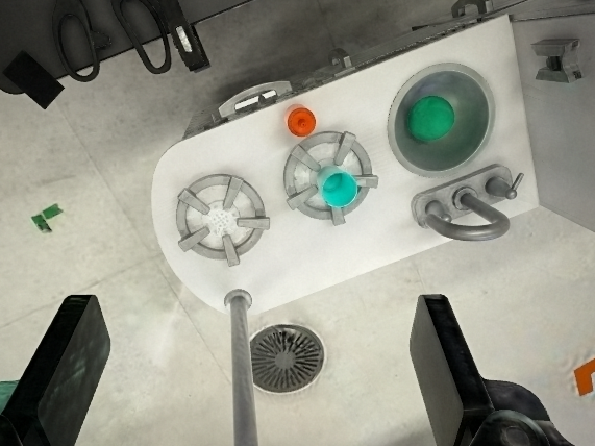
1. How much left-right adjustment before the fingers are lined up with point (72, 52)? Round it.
Left by 17 centimetres.
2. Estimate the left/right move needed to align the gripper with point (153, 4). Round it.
Left by 10 centimetres.
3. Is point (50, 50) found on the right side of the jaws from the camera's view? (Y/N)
N.
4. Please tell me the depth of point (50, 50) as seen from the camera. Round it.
39 centimetres.
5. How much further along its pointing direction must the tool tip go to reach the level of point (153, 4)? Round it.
32 centimetres.
